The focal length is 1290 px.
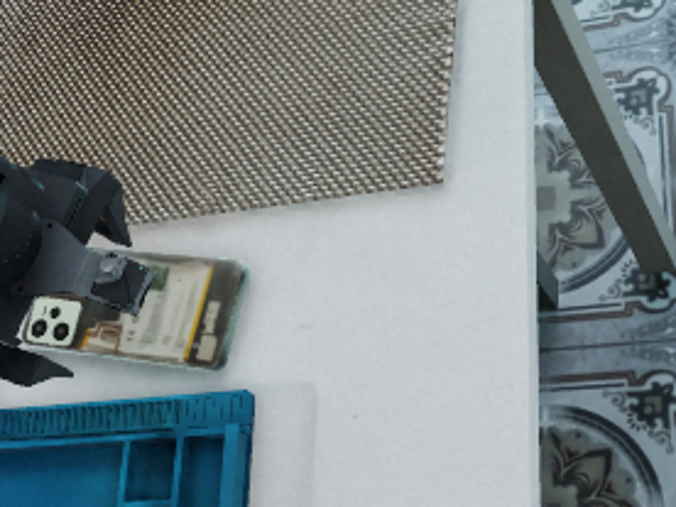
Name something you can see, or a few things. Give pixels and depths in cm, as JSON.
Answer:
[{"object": "blue repair mat", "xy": [160, 491], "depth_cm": 81.2}]

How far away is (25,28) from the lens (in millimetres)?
1018

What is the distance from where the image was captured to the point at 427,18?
2.850 ft

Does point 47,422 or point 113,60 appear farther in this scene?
point 113,60

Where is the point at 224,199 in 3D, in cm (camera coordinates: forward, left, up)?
(87.9, 7.8, 3.7)

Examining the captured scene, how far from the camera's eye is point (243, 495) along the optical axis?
0.788 metres

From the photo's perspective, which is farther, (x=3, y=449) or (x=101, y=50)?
(x=101, y=50)

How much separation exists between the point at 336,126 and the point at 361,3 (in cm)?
9.5

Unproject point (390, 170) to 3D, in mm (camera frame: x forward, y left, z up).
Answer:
(835, -34, 54)

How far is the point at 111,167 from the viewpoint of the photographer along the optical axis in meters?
0.929

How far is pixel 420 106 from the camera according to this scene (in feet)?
2.770

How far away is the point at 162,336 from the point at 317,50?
226 mm

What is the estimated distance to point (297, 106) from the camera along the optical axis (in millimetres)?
885

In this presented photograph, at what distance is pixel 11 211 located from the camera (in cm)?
70.0

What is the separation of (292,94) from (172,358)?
0.201m

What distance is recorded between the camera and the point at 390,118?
33.46 inches

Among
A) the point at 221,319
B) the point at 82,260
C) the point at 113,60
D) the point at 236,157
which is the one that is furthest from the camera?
the point at 113,60

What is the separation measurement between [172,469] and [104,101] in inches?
11.61
